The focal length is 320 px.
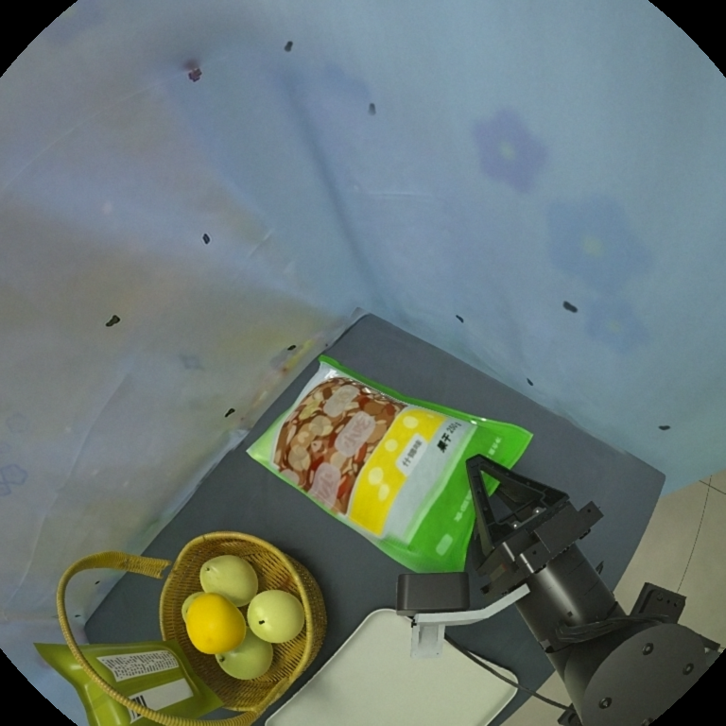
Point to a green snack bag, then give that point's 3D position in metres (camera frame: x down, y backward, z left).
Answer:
[399,505], at (0.102, -0.211, -0.026)

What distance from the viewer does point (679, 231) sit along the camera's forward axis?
0.130m

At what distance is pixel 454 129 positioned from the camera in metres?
0.238

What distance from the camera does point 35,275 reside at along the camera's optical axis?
0.179 metres

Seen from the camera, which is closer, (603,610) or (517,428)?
(603,610)

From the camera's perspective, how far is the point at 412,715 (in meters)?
0.213

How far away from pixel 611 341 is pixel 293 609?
1.481 ft

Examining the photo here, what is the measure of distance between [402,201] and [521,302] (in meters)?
0.189

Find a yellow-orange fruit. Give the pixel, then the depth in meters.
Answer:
(222,617), 0.240 meters

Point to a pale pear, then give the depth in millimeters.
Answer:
[283, 616], 268 millimeters

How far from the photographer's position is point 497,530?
6.91 inches

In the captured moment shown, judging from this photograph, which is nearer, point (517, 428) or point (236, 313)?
point (517, 428)

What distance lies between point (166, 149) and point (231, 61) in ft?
0.514

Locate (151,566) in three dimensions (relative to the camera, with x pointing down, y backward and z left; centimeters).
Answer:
(26.7, -29.1, 27.7)

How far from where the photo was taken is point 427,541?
19.9 cm

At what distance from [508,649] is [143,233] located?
614 mm

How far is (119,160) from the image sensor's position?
0.641 ft

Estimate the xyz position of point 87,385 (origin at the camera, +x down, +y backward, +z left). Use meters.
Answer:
(0.026, -0.277, 0.326)

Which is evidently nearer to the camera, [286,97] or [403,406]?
[403,406]

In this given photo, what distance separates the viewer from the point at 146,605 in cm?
36.3
